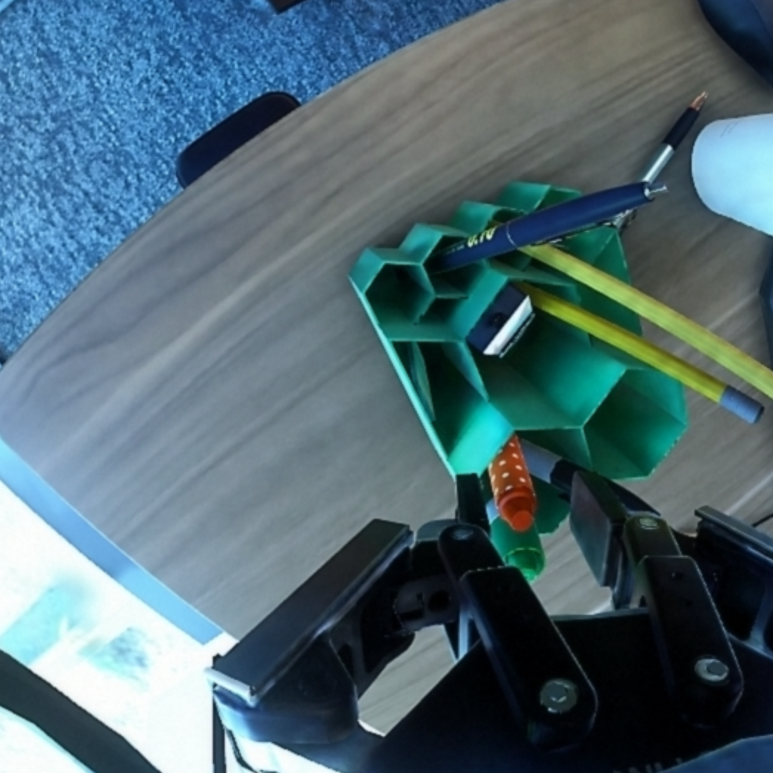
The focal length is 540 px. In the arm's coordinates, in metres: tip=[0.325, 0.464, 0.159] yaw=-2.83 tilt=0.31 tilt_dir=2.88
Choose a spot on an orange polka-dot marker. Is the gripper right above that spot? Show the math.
Orange polka-dot marker: pixel (509, 478)
Going straight down, the gripper lands at: (427, 370)
Error right in the picture ≈ 0.001 m
Error up in the picture ≈ -0.003 m
Picture right, in the arm's axes = (cos(yaw), sin(yaw)) = (cos(-2.83), sin(-2.83)) = (-0.952, -0.307)
Picture up, in the arm's axes = (-sin(yaw), cos(yaw)) = (0.307, -0.952)
Move = error right × picture right + error up × picture up = 0.001 × (-0.952, -0.307) + (-0.003) × (0.307, -0.952) = (-0.002, 0.003) m
Target = tip + move = (0.325, 0.464) + (-0.002, 0.003) = (0.323, 0.467) m
Distance to move = √((-0.002)² + 0.003²) = 0.004 m
Lined up (within 0.02 m)? 0.004 < 0.02, so yes
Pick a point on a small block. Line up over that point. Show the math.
Small block: pixel (501, 337)
Going straight down, the gripper lands at: (427, 370)
Error right in the picture ≈ 0.008 m
Error up in the picture ≈ 0.039 m
Picture right, in the arm's axes = (cos(yaw), sin(yaw)) = (cos(-2.83), sin(-2.83)) = (-0.952, -0.307)
Picture up, in the arm's axes = (-sin(yaw), cos(yaw)) = (0.307, -0.952)
Move = error right × picture right + error up × picture up = 0.008 × (-0.952, -0.307) + 0.039 × (0.307, -0.952) = (0.004, -0.040) m
Target = tip + move = (0.325, 0.464) + (0.004, -0.040) = (0.329, 0.424) m
Distance to move = √(0.004² + (-0.040)²) = 0.040 m
Lined up before the move (within 0.02 m)? 0.040 ≥ 0.02, so no
